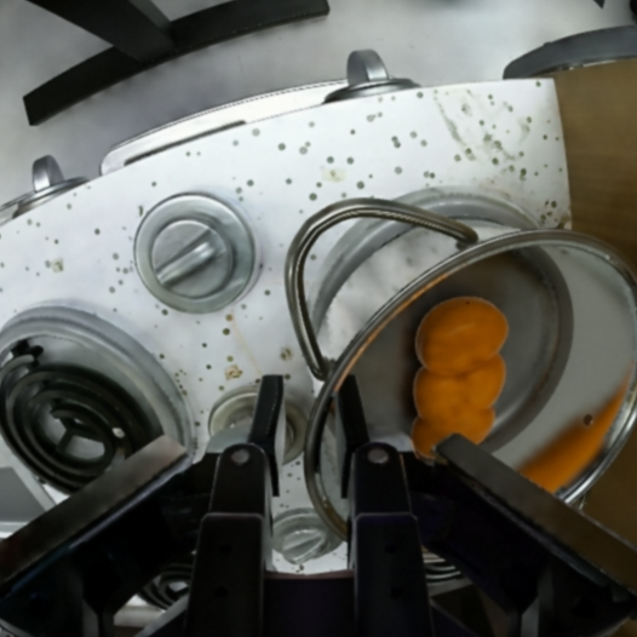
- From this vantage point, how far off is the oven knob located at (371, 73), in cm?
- 16.7 cm
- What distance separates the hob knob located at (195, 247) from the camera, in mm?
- 143 mm
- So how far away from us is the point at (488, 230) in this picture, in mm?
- 110 mm
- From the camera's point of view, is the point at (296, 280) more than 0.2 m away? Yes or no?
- no
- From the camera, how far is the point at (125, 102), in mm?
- 602 mm
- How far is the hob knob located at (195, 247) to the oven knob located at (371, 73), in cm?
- 11.9 cm
